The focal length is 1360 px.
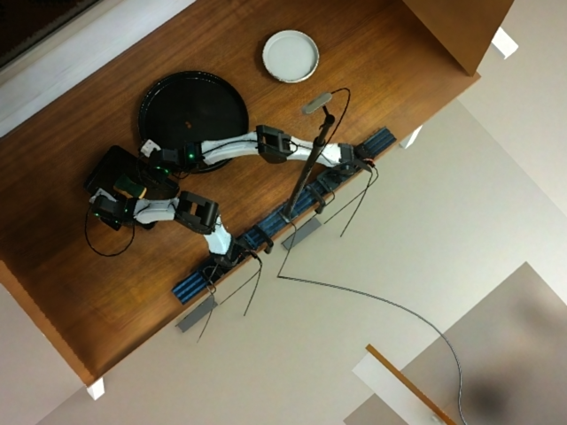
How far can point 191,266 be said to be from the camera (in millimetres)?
4294

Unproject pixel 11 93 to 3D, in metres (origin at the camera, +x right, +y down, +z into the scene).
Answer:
(-0.828, -0.362, 4.125)

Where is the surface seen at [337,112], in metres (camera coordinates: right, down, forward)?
(0.178, -0.330, 4.501)

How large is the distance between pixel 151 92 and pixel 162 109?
0.066 m

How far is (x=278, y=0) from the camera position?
4604 mm

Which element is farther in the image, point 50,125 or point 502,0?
point 50,125

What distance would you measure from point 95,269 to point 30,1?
2.974ft

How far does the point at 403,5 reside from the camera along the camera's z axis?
15.241 ft

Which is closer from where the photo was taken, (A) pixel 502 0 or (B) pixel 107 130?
(A) pixel 502 0

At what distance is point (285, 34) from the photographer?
14.913 ft

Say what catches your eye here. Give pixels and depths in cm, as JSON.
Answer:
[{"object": "pale grey plate", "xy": [279, 58], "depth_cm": 452.1}]

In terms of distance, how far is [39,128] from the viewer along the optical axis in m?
4.380

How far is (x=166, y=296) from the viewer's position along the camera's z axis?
425.6cm

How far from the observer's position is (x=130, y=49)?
449.6 centimetres

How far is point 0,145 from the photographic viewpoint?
14.270ft

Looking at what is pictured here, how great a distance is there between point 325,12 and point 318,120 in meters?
0.395

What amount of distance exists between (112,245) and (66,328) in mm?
300

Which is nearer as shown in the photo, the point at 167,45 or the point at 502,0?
the point at 502,0
